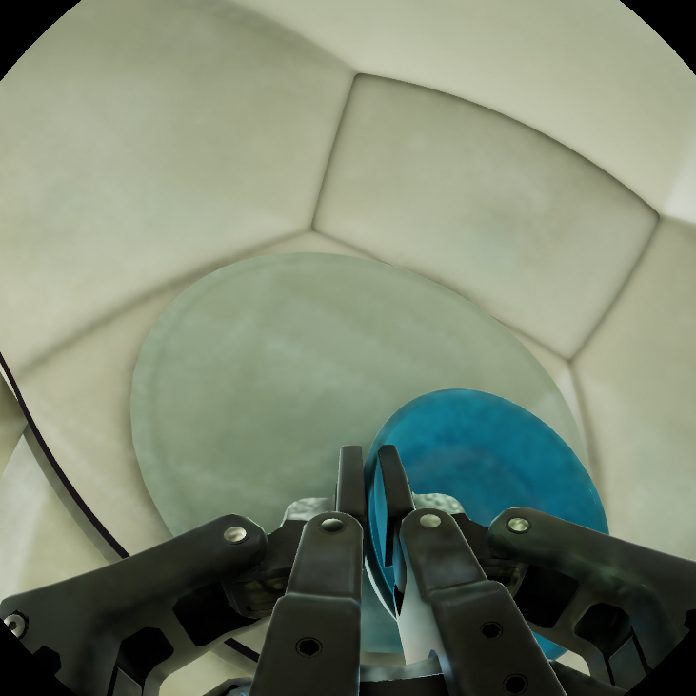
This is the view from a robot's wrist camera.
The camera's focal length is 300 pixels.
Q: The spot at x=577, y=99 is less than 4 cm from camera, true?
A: Nope.
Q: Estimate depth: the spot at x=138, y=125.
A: About 10.8 cm.
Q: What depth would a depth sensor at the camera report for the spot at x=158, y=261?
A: About 18.2 cm.
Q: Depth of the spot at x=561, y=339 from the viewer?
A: About 29.1 cm.
